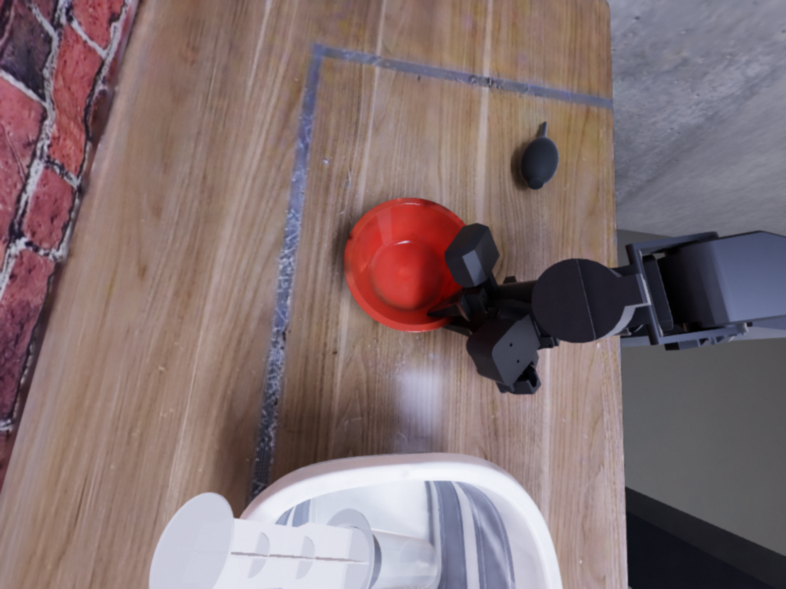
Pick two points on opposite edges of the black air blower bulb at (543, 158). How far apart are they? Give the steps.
Actual size ≈ 5.4 cm
Edges: (526, 146), (557, 168)
Apparent size = √((557 - 526)² + (168 - 146)²) = 38 px
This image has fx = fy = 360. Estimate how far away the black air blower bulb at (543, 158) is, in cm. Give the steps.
Depth = focal length × actual size / apparent size = 360 × 5.4 / 38 = 51.2 cm
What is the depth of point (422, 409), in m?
0.461
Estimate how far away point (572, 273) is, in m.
0.242
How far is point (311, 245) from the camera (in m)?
0.482
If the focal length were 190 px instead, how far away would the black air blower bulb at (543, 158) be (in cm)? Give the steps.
Depth = focal length × actual size / apparent size = 190 × 5.4 / 38 = 27.0 cm
